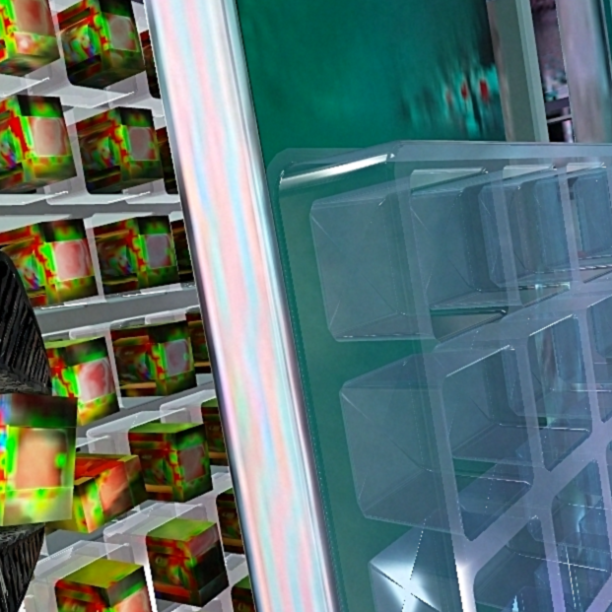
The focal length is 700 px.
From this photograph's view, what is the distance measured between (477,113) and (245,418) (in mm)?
196

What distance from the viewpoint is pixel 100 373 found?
0.283 metres

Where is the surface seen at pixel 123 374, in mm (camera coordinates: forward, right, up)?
(323, -84, -31)

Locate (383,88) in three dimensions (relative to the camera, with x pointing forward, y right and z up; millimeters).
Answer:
(240, 27, 74)

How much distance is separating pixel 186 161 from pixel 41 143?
116mm

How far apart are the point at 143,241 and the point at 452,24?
0.536 ft

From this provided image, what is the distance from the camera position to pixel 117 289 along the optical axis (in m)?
0.322

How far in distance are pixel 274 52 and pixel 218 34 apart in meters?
0.021

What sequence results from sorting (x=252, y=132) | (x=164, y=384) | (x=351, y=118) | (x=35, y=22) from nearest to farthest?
1. (x=252, y=132)
2. (x=351, y=118)
3. (x=35, y=22)
4. (x=164, y=384)

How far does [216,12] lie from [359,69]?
0.224 feet

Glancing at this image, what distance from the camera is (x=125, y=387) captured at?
0.332 m

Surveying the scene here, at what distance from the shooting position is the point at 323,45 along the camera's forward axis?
20.9cm

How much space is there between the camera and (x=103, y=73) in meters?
0.312

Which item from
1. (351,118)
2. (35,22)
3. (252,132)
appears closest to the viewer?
(252,132)

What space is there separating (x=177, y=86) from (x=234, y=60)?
1.8 centimetres

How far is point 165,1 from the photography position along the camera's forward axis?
0.178 m

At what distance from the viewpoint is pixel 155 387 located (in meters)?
0.317

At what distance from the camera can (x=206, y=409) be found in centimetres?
36.6

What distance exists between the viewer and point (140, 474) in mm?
296

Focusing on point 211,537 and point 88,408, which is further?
point 211,537

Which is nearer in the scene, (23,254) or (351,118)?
(351,118)

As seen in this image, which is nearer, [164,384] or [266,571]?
[266,571]

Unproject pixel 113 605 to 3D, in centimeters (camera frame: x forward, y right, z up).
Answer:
(27.9, -7.6, -11.9)
